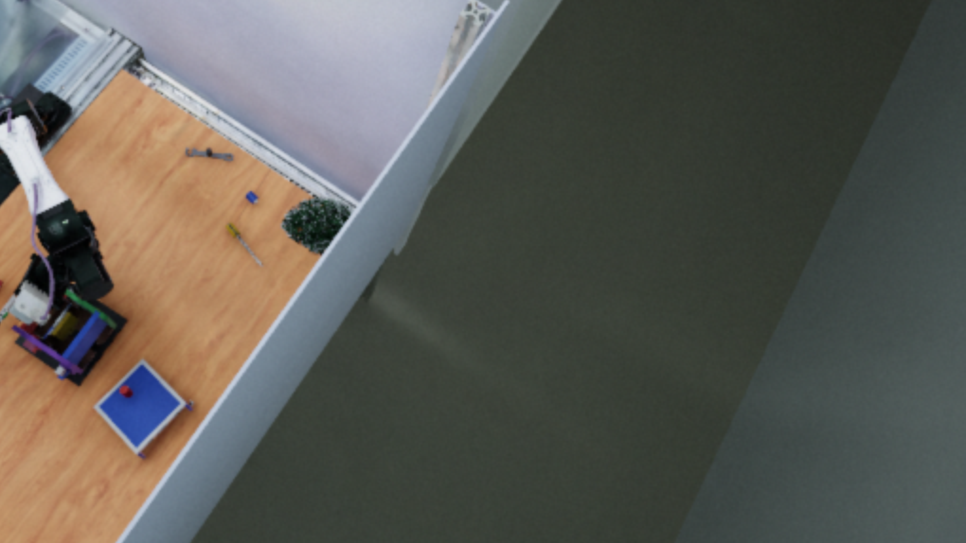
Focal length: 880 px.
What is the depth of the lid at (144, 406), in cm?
164.8
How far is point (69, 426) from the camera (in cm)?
177.6
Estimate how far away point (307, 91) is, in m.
1.690
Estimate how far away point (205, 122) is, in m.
2.042
